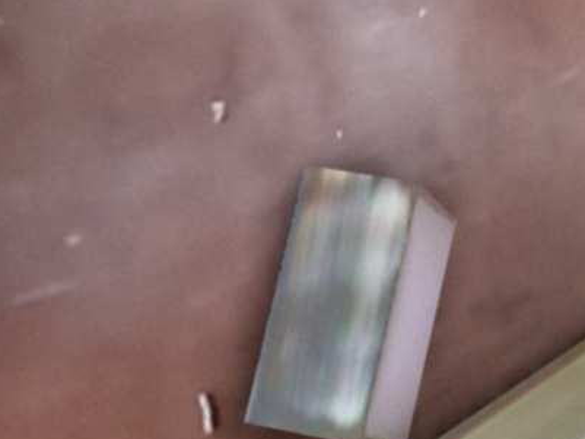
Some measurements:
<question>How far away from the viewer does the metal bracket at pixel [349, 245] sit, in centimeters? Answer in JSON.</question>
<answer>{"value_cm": 25.5}</answer>
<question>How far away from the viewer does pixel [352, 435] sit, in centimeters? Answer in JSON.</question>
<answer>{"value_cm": 24.6}</answer>
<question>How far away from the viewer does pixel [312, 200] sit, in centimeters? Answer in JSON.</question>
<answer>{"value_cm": 26.0}</answer>
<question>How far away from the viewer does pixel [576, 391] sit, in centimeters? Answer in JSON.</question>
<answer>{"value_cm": 28.2}</answer>
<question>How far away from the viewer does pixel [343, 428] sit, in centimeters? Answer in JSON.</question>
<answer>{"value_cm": 24.7}</answer>
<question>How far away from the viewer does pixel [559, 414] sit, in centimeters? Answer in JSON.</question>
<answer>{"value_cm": 27.3}</answer>
